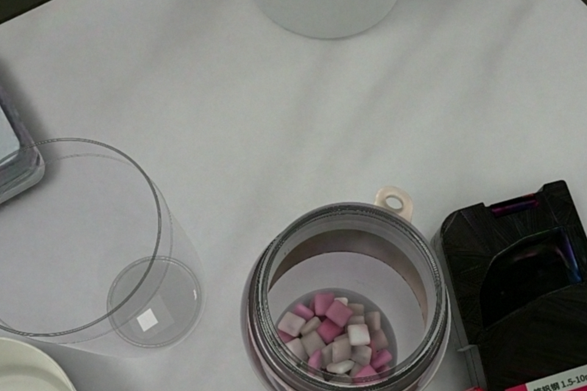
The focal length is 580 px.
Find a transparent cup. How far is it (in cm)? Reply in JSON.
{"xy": [30, 267], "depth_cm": 29.8}
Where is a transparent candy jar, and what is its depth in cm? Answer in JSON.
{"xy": [326, 262], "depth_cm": 31.3}
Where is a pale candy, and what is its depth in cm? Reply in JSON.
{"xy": [293, 323], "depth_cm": 36.3}
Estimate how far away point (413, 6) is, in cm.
46.0
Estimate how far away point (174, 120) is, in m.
0.421
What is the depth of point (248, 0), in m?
0.455
